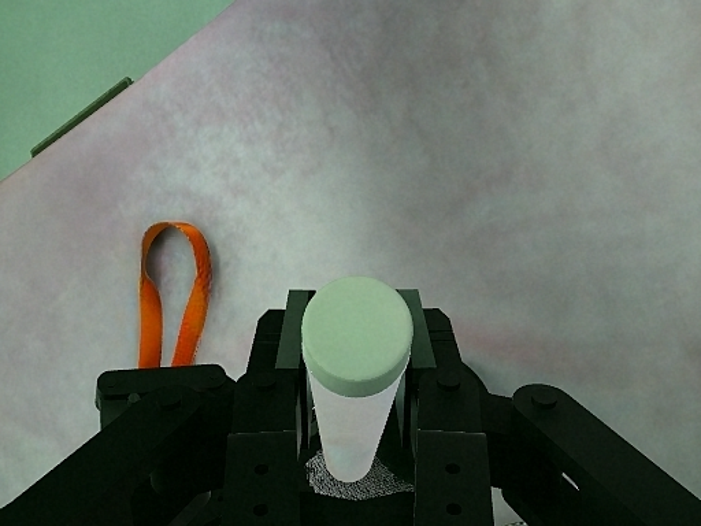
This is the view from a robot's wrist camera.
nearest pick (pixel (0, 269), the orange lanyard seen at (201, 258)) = The orange lanyard seen at (201, 258)
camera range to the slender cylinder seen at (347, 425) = 7.1 inches
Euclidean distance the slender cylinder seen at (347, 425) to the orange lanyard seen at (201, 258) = 13.9 inches
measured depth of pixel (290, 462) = 5.0 inches
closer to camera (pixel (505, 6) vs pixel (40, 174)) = Pixel (505, 6)
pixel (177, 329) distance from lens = 21.4 inches
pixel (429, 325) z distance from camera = 7.3 inches
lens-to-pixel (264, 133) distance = 19.8 inches
